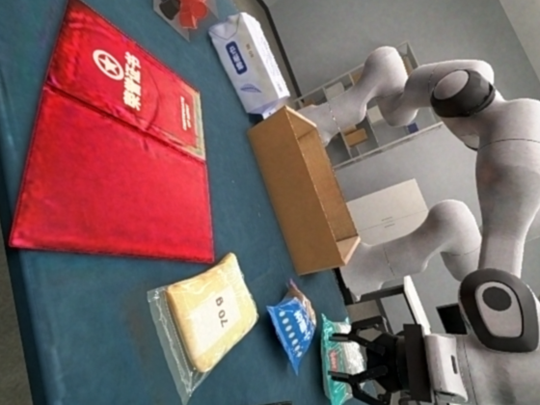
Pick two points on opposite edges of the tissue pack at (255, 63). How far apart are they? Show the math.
True size ≈ 12.9 cm
Edges: (227, 76), (272, 56)
Apparent size = √((272 − 227)² + (76 − 56)²) = 49 px
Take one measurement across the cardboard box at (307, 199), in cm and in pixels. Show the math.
True size ≈ 36.1 cm
Edges: (276, 110), (332, 267)
Apparent size = √((332 − 276)² + (267 − 110)²) = 167 px
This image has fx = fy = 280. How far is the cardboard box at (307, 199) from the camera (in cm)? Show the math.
Depth = focal length × true size / apparent size = 280 × 36.1 / 167 = 60.5 cm
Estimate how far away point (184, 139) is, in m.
0.431
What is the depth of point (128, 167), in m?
0.321
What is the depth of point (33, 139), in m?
0.245
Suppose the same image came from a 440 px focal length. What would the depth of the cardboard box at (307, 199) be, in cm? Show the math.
Depth = focal length × true size / apparent size = 440 × 36.1 / 167 = 95.1 cm
